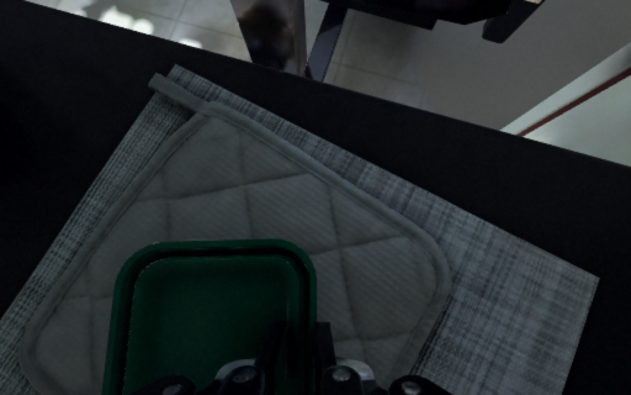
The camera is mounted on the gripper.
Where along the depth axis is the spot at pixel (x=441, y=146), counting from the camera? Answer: roughly 21.0 centimeters
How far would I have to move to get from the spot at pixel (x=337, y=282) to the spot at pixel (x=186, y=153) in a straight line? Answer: roughly 13.0 centimeters
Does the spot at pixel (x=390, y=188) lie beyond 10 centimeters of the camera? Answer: yep
